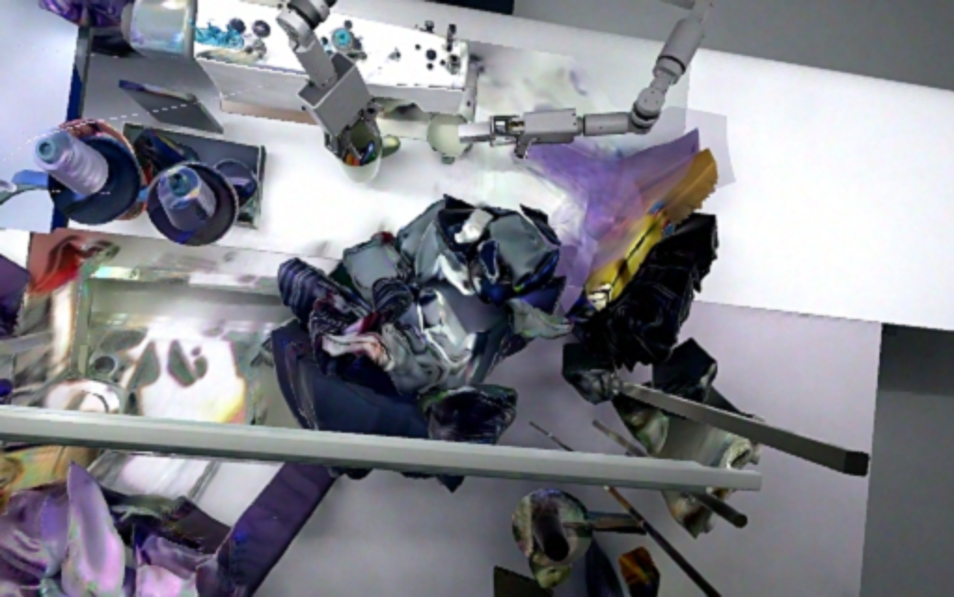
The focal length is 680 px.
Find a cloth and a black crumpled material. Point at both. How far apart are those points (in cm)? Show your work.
Cloth: at (677, 198), depth ≈ 135.2 cm
Black crumpled material: at (692, 249), depth ≈ 129.1 cm
Difference in the image plane ≈ 10.5 cm
Depth difference = 135.2 - 129.1 = 6.1 cm
Total distance = sqrt(difference in the image plane^2 + depth difference^2) = sqrt(10.5^2 + 6.1^2) = 12.1 cm
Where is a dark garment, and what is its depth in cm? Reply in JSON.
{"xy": [371, 372], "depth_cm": 117.3}
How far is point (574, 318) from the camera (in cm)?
136.8
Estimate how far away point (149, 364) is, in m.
1.454
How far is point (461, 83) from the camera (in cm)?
121.4
